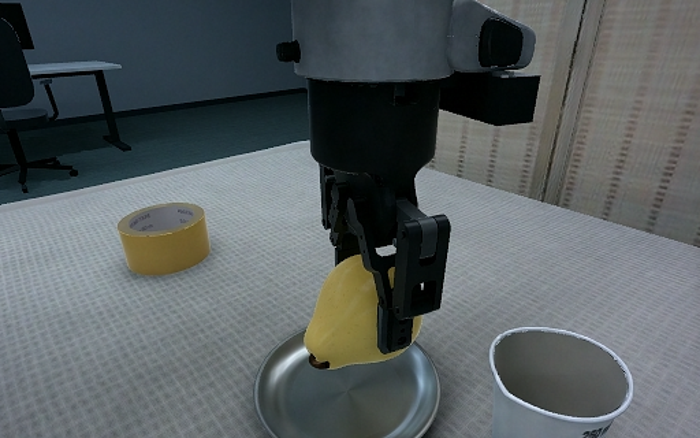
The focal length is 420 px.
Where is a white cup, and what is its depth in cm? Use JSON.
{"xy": [550, 366], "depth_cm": 27.1}
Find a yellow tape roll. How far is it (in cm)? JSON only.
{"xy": [164, 237], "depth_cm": 46.7}
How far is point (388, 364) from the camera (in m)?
0.350
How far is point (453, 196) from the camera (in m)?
0.695
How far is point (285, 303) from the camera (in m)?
0.434
